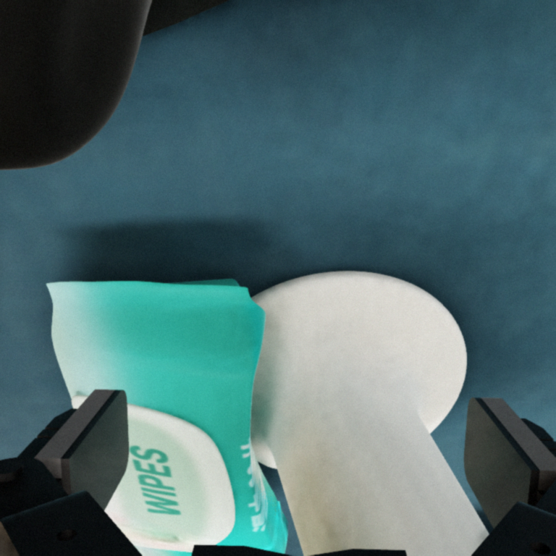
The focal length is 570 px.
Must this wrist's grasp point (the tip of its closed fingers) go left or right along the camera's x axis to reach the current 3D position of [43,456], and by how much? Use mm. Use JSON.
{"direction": "left", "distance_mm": 49}

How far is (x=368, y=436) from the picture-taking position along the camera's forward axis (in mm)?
233

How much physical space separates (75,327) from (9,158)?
119 millimetres

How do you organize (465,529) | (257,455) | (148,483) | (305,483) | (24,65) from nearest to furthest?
1. (24,65)
2. (465,529)
3. (305,483)
4. (148,483)
5. (257,455)

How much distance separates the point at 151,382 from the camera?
22.3cm

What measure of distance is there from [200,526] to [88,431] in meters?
0.181

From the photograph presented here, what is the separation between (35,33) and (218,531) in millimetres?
240

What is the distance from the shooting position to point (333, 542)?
0.693 feet

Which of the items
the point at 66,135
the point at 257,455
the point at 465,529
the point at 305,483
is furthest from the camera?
the point at 257,455

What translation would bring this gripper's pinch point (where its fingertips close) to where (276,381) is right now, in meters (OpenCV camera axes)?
(-0.005, 0.012, 0.118)

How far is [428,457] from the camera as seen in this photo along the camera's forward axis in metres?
0.231

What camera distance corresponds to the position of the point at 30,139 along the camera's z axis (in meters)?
0.116

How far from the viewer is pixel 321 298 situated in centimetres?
26.4

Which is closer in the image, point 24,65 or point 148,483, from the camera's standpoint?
point 24,65

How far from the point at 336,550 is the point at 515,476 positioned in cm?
11.7

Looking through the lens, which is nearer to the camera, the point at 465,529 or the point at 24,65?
the point at 24,65

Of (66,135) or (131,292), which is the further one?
(131,292)

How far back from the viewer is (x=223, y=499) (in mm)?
259

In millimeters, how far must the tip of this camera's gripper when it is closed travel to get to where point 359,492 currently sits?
84

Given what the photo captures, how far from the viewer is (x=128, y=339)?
21.9cm

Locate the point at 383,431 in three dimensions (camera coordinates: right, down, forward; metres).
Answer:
(0.043, 0.063, 0.235)

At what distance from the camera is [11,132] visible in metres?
0.111

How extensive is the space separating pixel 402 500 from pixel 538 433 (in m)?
0.095

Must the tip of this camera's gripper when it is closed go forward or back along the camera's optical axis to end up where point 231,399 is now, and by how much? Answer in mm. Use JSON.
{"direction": "forward", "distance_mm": 73}

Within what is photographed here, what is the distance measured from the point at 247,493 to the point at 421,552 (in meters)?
0.091

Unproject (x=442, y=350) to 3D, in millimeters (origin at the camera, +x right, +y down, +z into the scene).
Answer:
(83, 36, 287)

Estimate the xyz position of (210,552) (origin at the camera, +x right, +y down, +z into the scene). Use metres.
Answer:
(-0.010, 0.040, 0.083)
